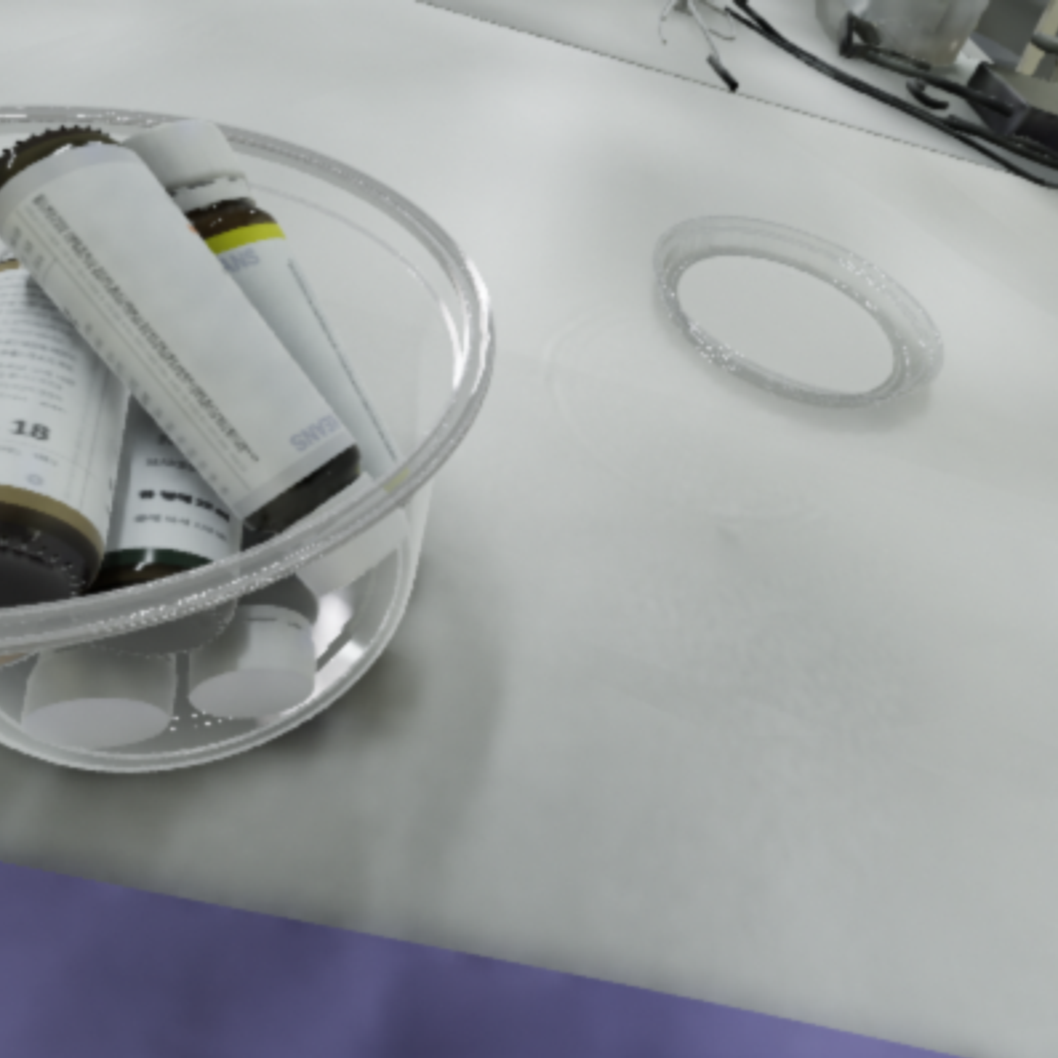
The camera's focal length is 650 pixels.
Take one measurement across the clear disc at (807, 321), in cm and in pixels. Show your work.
True size ≈ 12.2 cm
Edge pixels: (655, 245), (931, 383)
Apparent size = √((931 - 655)² + (383 - 245)²) = 309 px
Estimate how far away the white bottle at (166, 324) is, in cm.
10.0
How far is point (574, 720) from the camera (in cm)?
14.6
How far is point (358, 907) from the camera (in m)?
0.116
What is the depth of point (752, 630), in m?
0.171
